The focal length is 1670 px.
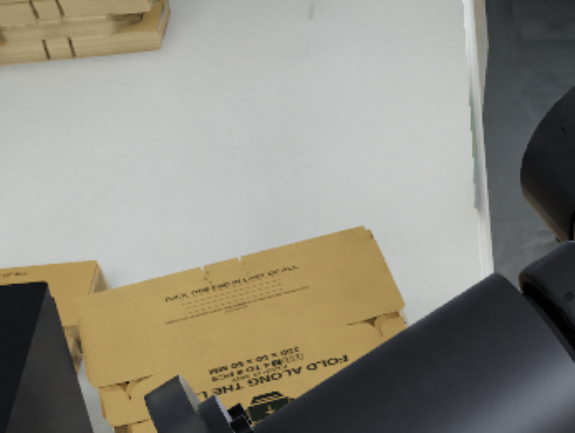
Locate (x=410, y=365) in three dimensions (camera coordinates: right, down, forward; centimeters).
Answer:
(4.5, 5.4, 60.7)

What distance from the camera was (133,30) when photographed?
2070mm

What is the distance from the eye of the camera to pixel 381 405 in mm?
599

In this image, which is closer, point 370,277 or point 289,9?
point 370,277

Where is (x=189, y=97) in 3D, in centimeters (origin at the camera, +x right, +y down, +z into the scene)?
(-11.6, -14.1, 197.2)

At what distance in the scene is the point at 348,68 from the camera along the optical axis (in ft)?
6.46

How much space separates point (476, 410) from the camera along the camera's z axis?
59.1 cm

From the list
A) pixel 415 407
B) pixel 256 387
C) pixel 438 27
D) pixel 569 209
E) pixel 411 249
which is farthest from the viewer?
pixel 438 27

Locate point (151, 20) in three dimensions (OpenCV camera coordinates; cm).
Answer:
(-17.0, -24.5, 208.5)

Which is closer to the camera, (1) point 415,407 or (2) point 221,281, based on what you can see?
(1) point 415,407

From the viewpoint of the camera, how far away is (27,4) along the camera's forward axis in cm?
205.1

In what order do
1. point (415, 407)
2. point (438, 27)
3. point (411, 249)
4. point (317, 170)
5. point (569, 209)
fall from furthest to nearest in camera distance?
point (438, 27), point (317, 170), point (411, 249), point (569, 209), point (415, 407)

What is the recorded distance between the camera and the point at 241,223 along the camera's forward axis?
173.7 cm

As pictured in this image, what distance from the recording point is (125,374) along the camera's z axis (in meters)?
1.30

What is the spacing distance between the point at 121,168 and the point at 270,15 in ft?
1.17

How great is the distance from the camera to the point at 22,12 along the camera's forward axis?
205.8 cm

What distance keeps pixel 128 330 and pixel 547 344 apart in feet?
2.59

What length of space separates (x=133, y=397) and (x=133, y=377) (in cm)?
2.4

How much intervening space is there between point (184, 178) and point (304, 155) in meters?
0.13

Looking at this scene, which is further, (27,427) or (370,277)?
(370,277)

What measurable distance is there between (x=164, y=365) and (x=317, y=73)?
735 millimetres

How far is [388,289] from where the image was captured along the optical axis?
134.0 cm

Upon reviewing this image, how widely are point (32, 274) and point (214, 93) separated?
0.40 metres
